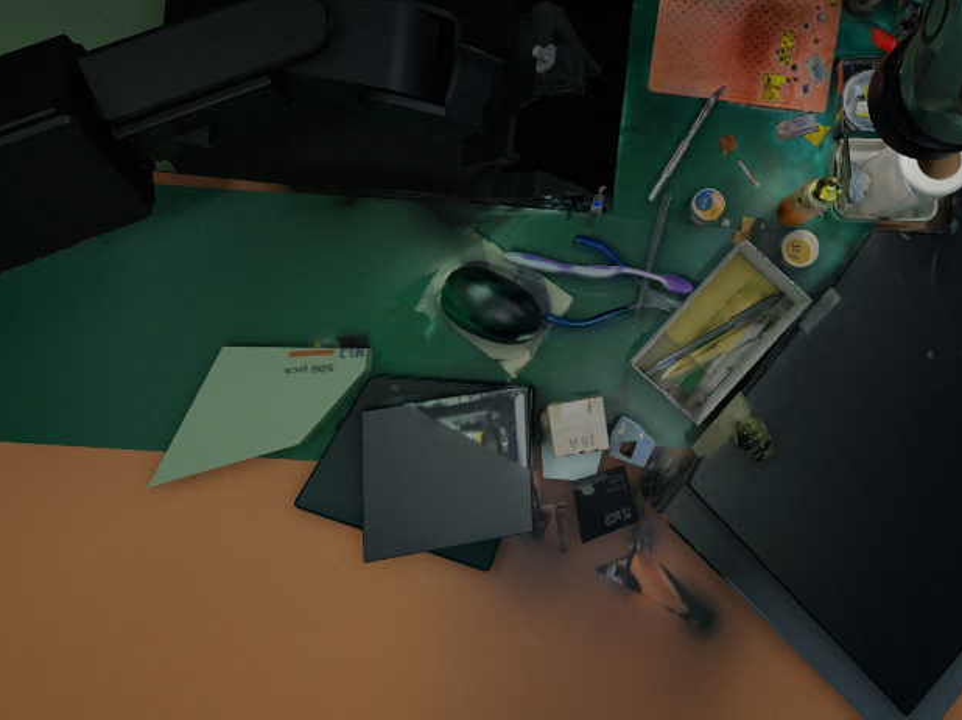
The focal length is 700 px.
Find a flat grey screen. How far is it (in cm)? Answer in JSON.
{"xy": [424, 504], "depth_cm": 67.1}
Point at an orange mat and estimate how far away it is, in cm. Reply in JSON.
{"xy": [709, 44], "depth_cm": 69.2}
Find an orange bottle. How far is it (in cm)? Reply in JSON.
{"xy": [791, 204], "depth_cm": 64.3}
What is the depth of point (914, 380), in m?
0.650
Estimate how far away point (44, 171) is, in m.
0.408
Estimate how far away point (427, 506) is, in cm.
67.1
